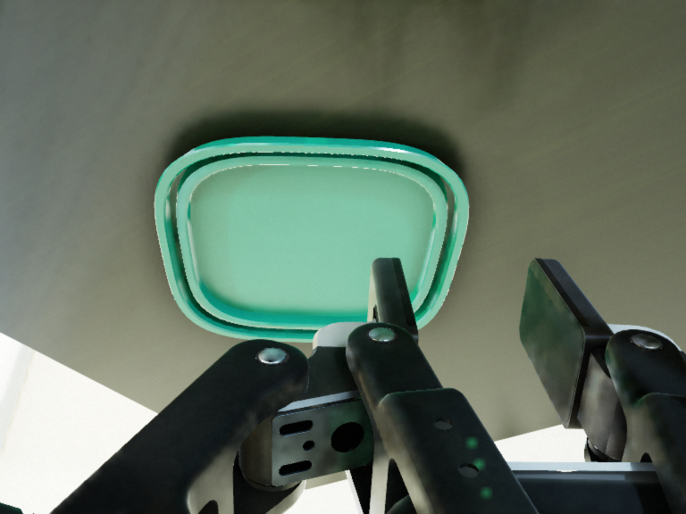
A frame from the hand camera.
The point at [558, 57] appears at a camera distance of 164 mm.
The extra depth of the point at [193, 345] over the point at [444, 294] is 39 mm.
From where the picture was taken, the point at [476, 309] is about 245 mm away.
